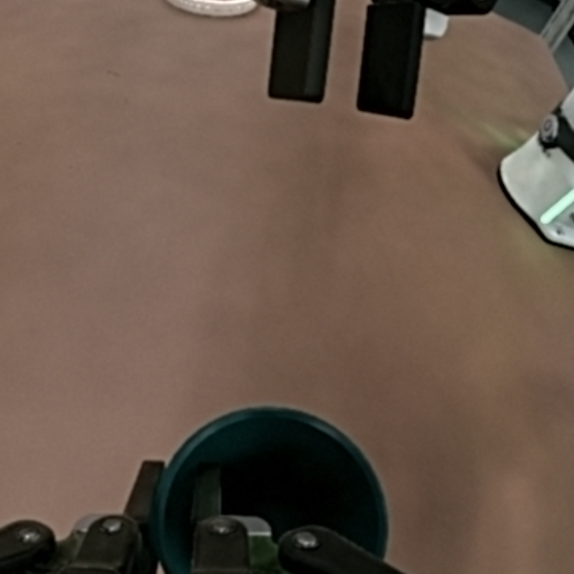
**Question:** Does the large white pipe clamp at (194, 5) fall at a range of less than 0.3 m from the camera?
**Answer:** No.

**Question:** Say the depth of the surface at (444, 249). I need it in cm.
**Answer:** ~63.4 cm.

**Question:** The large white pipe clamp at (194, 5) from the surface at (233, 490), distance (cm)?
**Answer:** ~82.2 cm.

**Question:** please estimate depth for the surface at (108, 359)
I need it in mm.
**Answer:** ~455 mm.

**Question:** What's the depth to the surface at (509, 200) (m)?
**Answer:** ~0.725 m.

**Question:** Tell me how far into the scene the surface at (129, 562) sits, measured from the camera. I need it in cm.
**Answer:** ~9.4 cm.

